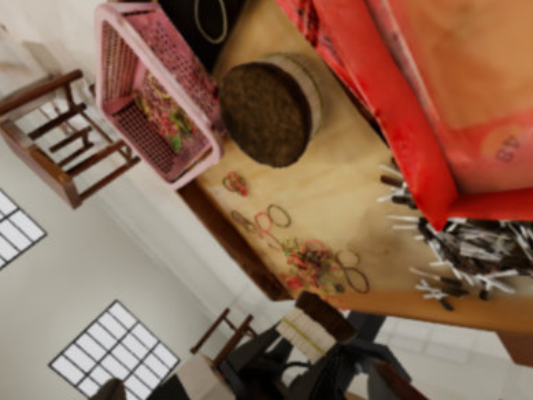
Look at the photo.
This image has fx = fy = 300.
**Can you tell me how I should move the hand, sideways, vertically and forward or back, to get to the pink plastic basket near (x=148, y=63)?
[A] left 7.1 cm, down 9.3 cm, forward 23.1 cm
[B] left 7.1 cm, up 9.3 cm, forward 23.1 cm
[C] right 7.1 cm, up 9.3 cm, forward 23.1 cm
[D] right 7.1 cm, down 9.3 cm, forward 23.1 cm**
B

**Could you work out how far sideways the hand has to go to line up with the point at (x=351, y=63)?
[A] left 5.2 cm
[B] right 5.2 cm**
B

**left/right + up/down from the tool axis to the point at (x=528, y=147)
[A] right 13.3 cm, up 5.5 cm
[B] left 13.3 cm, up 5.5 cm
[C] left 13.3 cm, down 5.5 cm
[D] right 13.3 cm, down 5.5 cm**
A

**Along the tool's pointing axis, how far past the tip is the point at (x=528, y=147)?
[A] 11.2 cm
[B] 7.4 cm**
B

